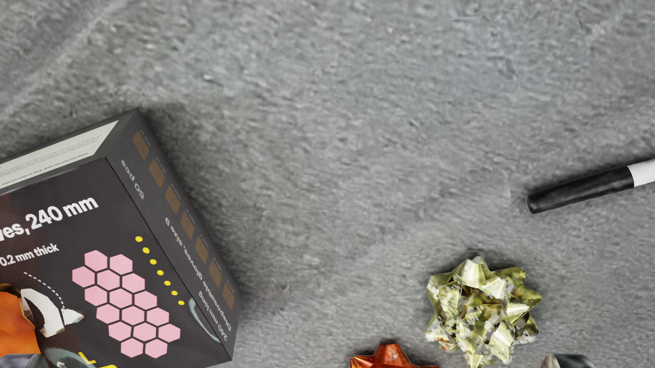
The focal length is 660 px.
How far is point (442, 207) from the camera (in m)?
0.36
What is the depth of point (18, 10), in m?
0.32
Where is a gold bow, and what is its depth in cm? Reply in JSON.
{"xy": [490, 315], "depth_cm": 37.2}
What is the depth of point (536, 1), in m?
0.31
